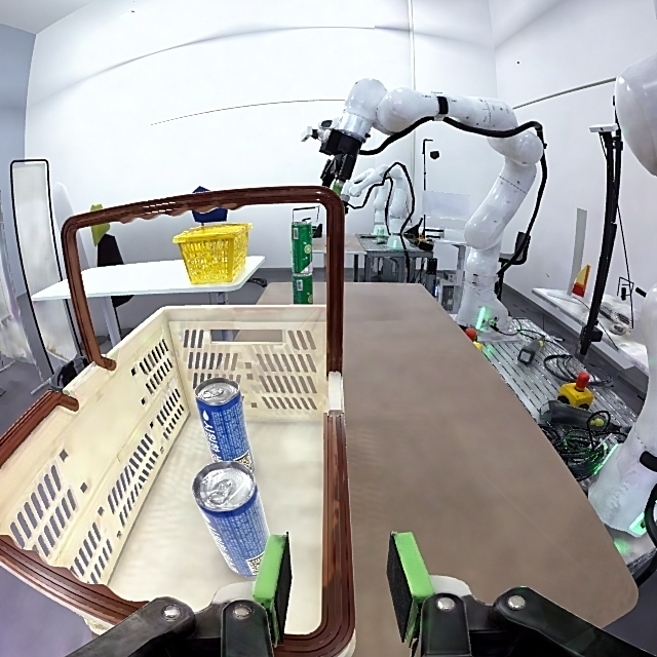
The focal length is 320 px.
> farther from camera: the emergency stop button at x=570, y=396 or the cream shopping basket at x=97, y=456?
the emergency stop button
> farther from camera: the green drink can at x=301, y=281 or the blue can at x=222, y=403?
the green drink can
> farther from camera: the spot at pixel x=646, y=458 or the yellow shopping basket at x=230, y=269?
the yellow shopping basket at x=230, y=269
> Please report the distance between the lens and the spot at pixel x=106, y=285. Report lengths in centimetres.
~122.2 centimetres
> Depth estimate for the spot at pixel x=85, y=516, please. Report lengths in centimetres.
~20.7 centimetres
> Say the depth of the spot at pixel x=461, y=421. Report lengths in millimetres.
~488 millimetres
